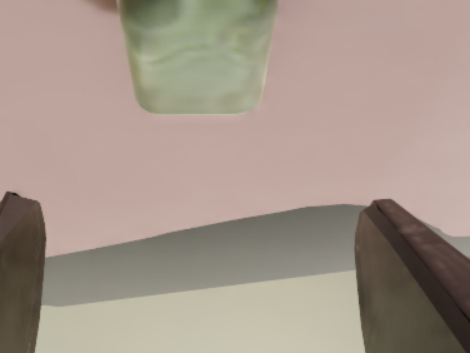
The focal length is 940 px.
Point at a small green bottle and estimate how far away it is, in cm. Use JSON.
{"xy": [203, 46], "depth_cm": 15.5}
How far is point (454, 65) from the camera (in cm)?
21.5
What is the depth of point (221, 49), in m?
0.156
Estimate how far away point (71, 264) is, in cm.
49.7
